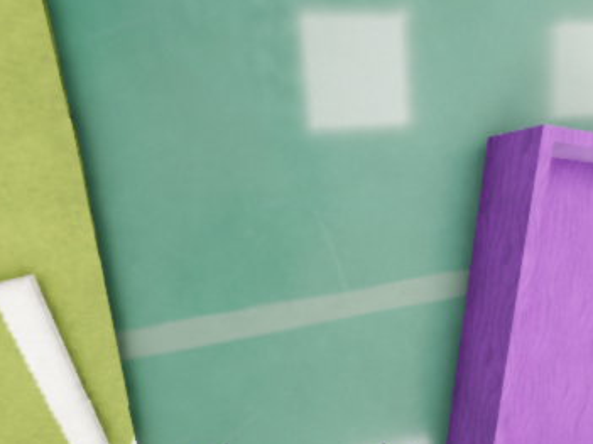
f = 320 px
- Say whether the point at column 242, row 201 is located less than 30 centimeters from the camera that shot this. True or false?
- true
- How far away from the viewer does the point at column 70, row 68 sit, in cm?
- approximately 16.3 centimeters
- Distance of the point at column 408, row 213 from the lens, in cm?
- approximately 19.8 centimeters
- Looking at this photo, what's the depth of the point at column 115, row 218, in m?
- approximately 0.171 meters
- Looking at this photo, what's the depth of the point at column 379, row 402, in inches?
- approximately 8.0 inches
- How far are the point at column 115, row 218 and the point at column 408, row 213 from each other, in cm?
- approximately 16.4 centimeters
